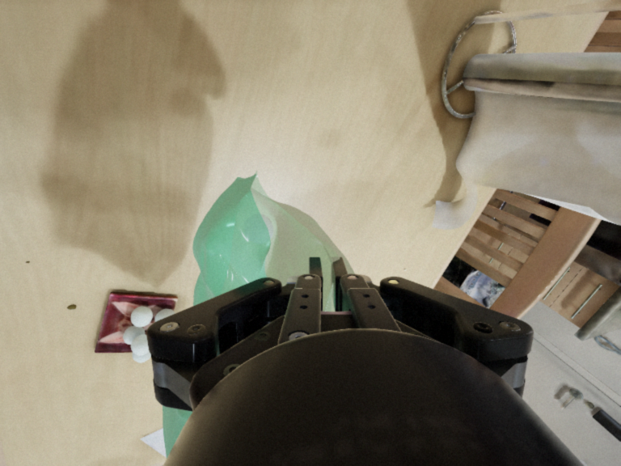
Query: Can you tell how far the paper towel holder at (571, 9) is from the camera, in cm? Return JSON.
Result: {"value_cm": 26.0}
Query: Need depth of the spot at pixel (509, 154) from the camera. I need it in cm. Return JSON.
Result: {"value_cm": 36.3}
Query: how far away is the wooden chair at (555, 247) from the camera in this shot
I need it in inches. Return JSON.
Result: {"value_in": 23.6}
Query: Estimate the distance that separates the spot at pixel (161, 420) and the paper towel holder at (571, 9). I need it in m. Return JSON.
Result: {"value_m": 0.771}
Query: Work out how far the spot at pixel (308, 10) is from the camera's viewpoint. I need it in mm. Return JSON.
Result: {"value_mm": 273}
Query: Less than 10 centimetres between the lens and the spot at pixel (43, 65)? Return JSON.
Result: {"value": false}
